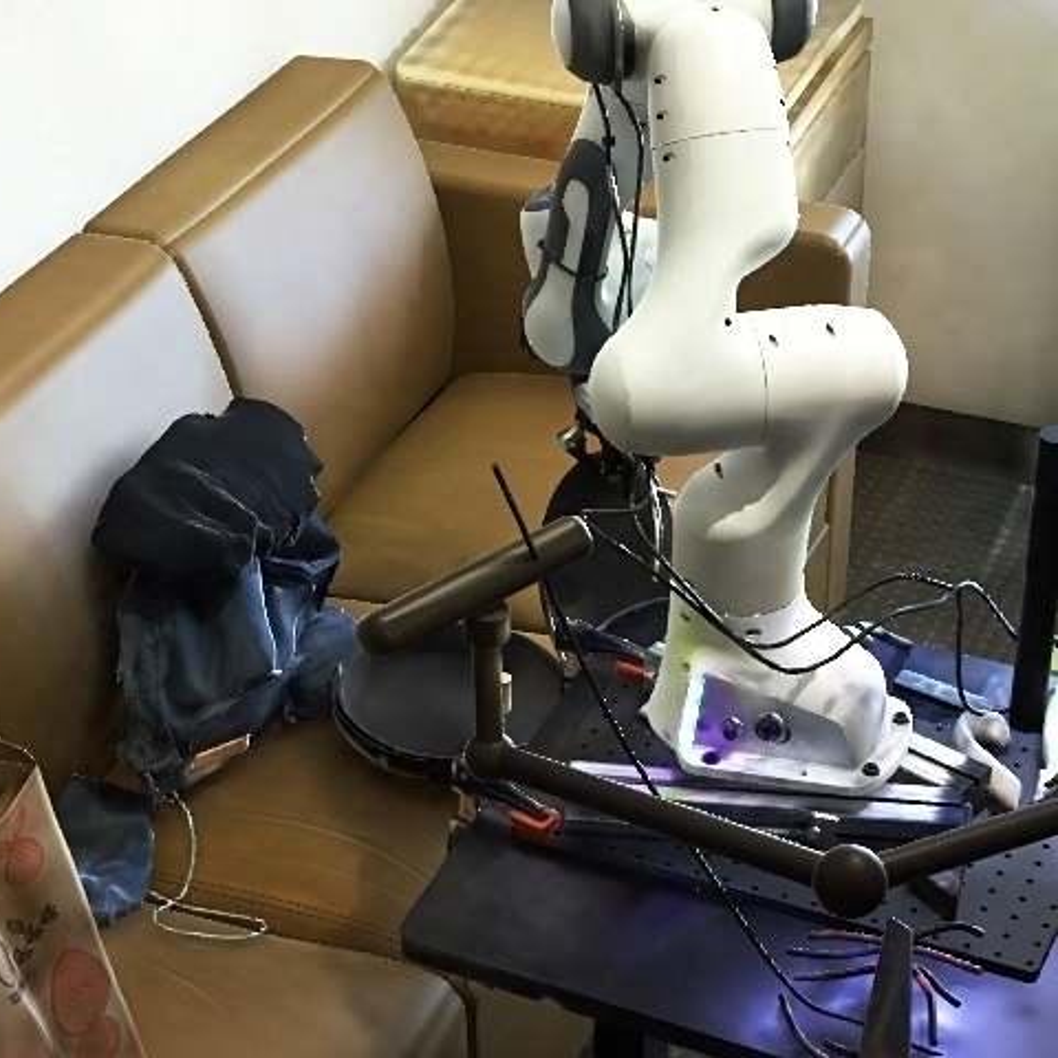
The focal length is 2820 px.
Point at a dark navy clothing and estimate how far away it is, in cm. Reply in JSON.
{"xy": [223, 470], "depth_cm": 299.5}
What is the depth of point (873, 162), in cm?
416.7
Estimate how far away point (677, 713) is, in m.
2.400
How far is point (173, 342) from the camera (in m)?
3.183
